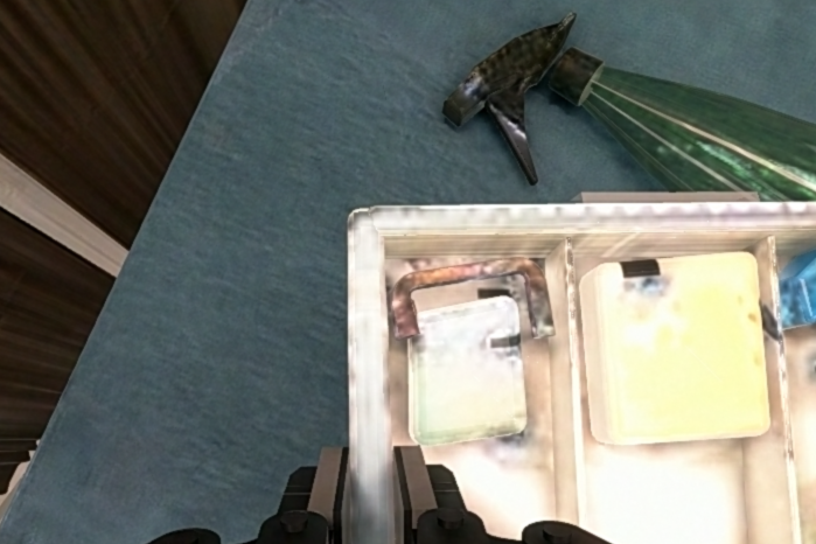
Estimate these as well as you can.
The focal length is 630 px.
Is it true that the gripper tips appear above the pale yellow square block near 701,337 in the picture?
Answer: No
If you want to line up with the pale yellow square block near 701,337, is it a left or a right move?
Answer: Right
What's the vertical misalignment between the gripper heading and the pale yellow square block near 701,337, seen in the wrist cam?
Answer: Up: 3.2 cm
